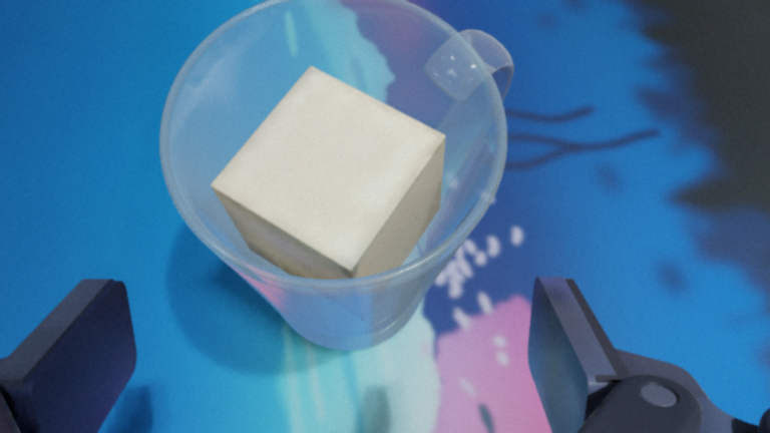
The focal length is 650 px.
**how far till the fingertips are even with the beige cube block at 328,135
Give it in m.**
For the fingertips to be even with the beige cube block at 328,135, the arm must advance 0.056 meters.

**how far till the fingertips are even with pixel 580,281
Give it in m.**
For the fingertips to be even with pixel 580,281, the arm must advance 0.126 meters.

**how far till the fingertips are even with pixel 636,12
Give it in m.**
For the fingertips to be even with pixel 636,12, the arm must advance 0.234 meters.

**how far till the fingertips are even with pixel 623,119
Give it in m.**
For the fingertips to be even with pixel 623,119, the arm must advance 0.186 meters.

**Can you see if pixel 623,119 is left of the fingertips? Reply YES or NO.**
NO.

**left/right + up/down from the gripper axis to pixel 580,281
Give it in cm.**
The sideways and vertical offset from the gripper's axis to pixel 580,281 is 9.9 centimeters to the right and 6.3 centimeters down.

